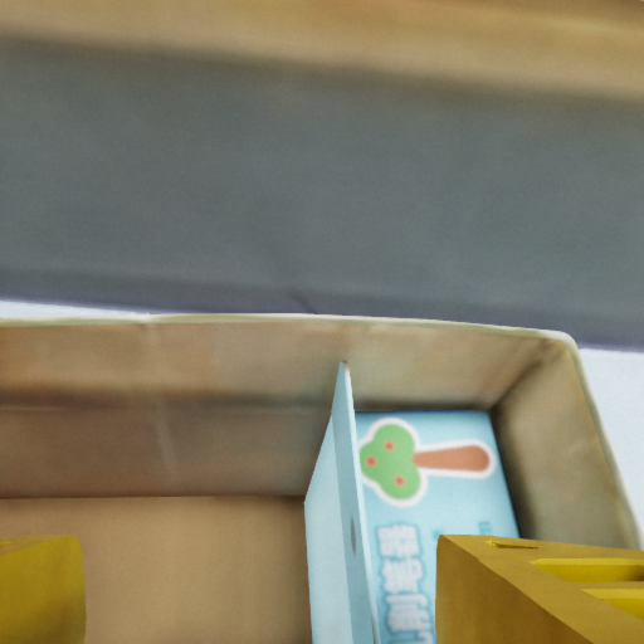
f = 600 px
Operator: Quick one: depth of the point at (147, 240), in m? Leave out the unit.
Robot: 0.170
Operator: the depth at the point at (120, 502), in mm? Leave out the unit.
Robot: 159
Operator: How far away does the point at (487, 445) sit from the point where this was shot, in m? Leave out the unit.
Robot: 0.119
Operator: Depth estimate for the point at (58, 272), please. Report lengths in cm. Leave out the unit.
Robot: 18.3
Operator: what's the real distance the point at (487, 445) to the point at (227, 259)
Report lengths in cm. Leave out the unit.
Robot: 9.4
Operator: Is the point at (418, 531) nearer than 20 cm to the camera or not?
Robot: yes
